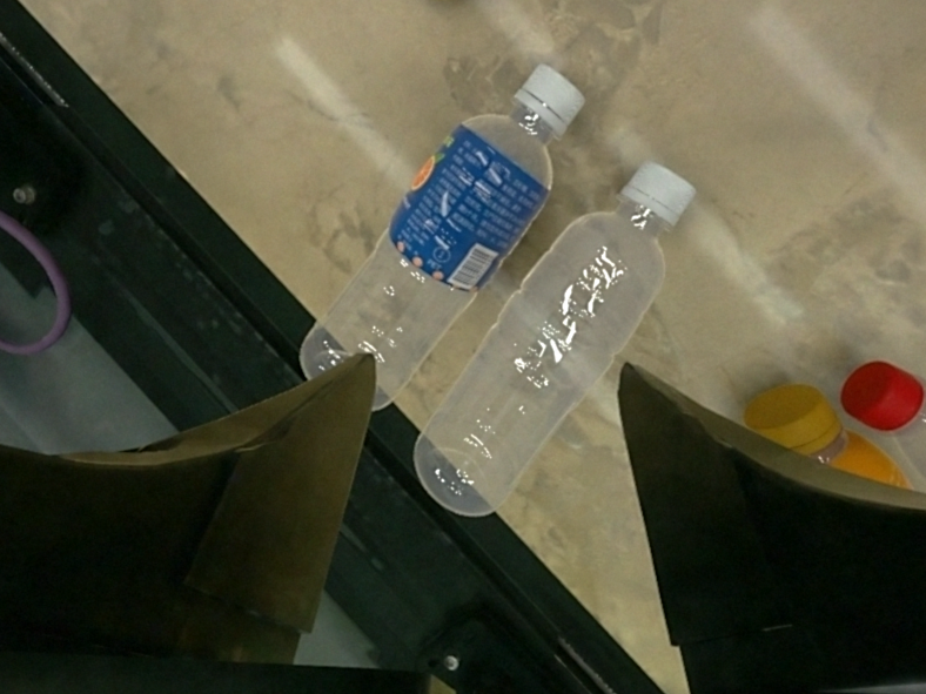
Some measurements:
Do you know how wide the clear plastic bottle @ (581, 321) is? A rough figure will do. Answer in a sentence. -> The true width of the clear plastic bottle @ (581, 321) is 6 centimetres.
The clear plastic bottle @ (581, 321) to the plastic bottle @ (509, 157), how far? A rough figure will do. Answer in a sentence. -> Taking depth into account, the clear plastic bottle @ (581, 321) and the plastic bottle @ (509, 157) are 8 centimetres apart.
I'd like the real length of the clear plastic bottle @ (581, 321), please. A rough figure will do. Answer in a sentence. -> In real life, the clear plastic bottle @ (581, 321) is about 19 centimetres long.
